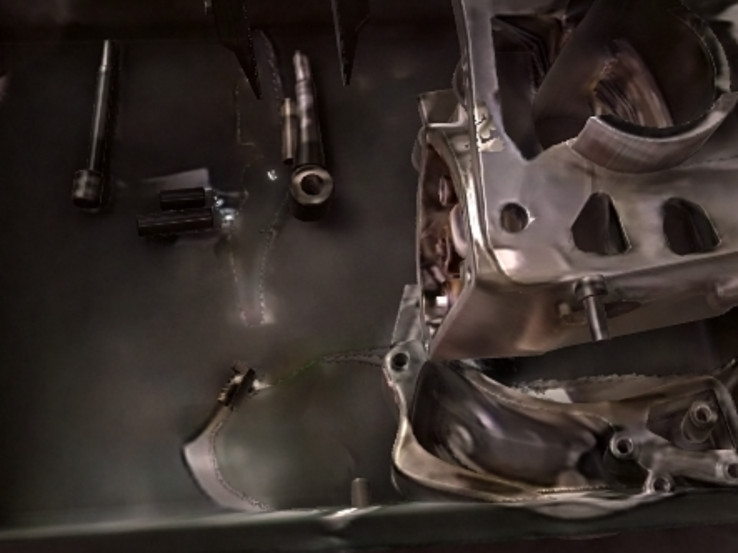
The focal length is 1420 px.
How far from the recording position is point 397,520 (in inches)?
20.25

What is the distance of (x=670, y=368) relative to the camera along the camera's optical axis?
0.599m

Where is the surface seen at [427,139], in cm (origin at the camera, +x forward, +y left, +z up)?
(52.2, -2.2, 5.1)

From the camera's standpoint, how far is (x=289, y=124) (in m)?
0.607

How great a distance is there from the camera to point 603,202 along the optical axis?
0.479 m

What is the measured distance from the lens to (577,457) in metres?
0.564

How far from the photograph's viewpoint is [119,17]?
24.04 inches

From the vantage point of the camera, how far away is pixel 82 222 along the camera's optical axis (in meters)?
0.593

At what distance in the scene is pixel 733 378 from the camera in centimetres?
58.9
